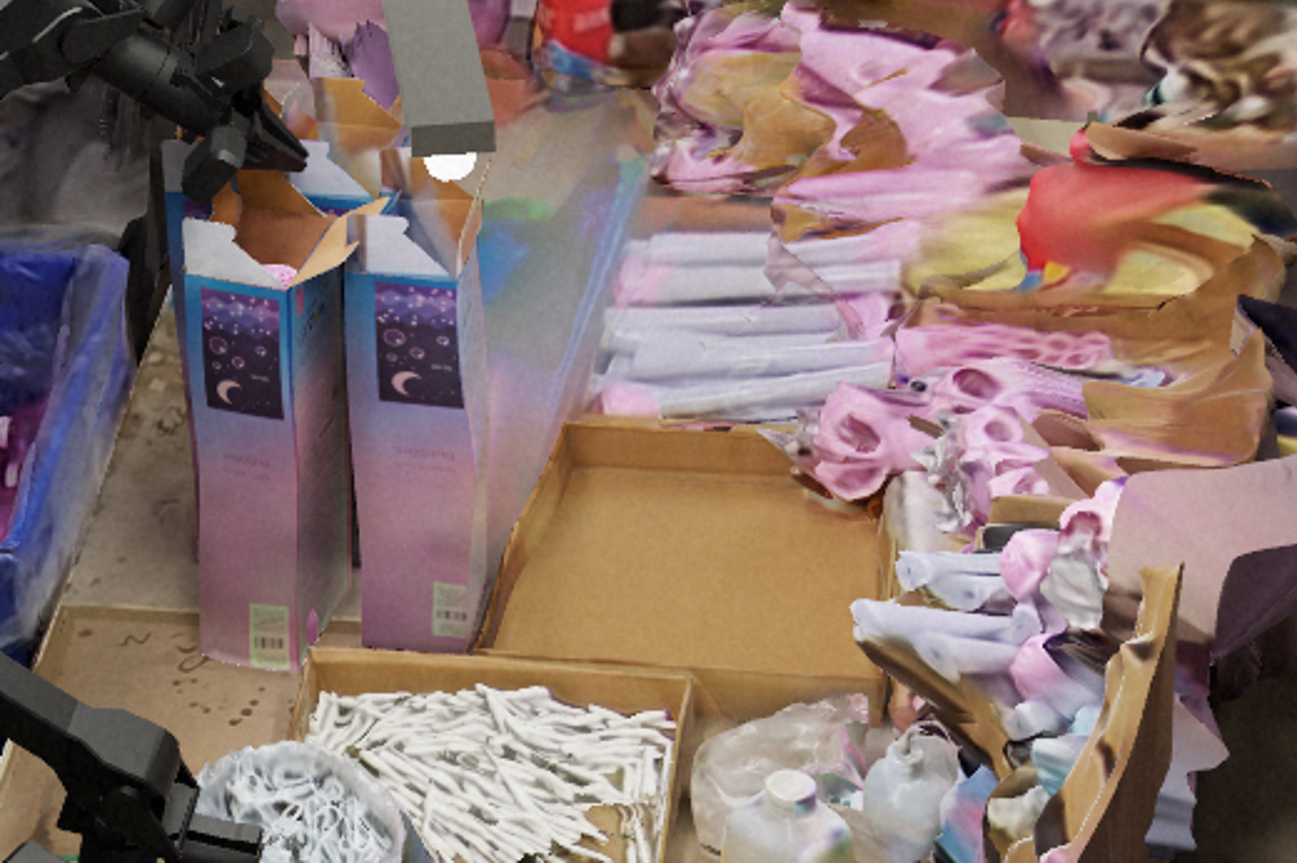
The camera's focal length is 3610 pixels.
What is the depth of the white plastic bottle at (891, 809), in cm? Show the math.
True size ≈ 6.4 cm
Edge pixels: (863, 809), (940, 809)
Apparent size = 940 − 863 = 77 px
Depth = focal length × true size ÷ apparent size = 3610 × 6.4 ÷ 77 = 300.1 cm
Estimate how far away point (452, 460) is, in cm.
319.7
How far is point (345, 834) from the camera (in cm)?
285.4
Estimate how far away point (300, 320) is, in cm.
311.3
